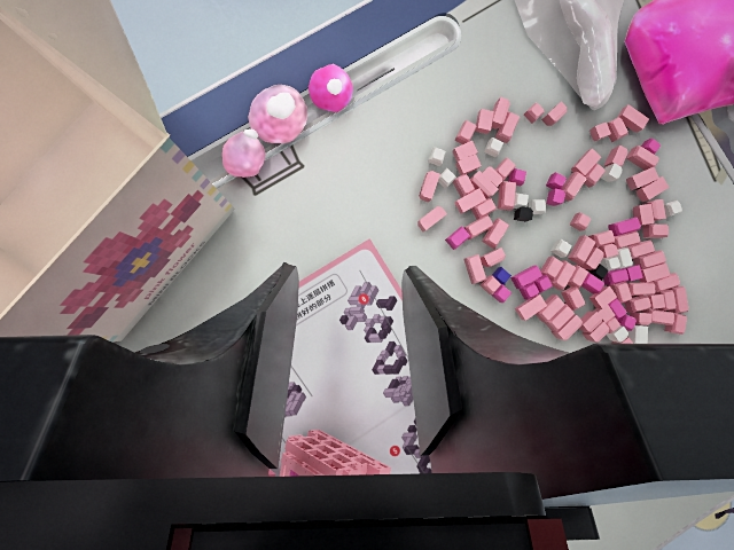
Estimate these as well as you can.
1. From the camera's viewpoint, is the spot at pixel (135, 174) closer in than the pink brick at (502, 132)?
Yes
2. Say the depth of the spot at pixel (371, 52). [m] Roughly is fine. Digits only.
0.25
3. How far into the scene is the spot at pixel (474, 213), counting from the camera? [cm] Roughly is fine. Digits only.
25
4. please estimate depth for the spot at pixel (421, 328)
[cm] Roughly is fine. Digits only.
12
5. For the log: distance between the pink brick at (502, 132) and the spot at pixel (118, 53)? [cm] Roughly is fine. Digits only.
20
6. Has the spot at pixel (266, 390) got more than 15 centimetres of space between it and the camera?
No
